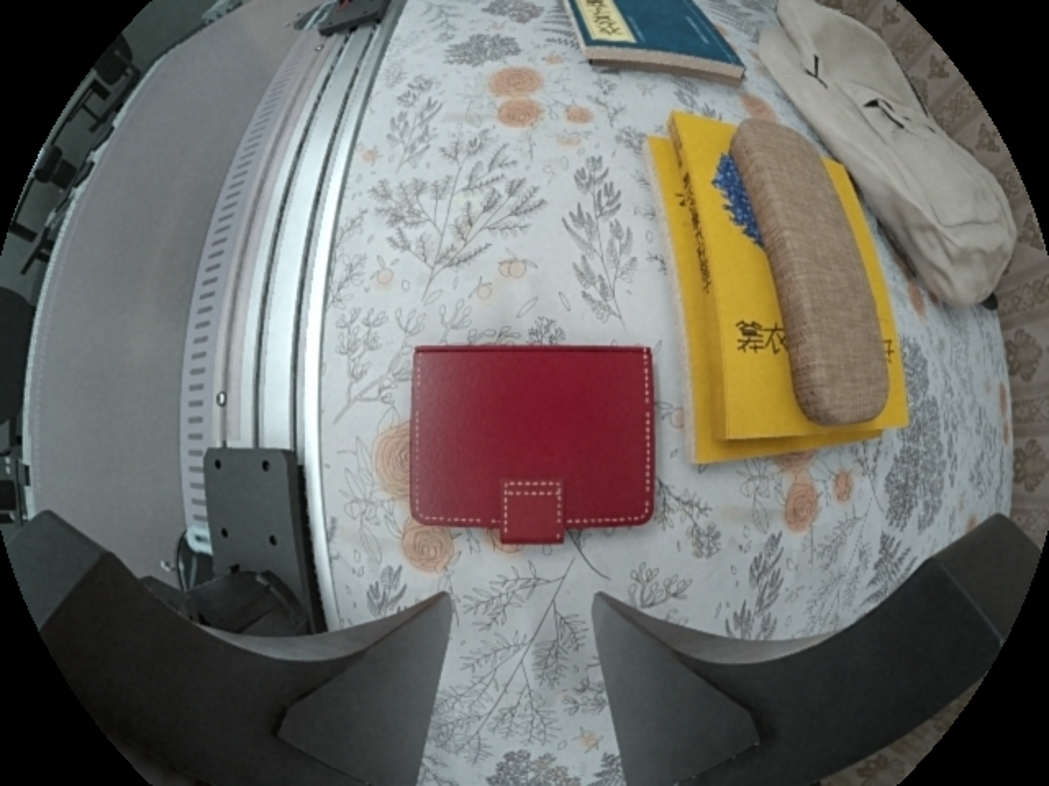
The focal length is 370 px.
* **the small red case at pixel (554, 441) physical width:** 0.105 m
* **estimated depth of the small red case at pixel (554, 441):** 0.154 m
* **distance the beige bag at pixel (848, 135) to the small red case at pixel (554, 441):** 0.334 m
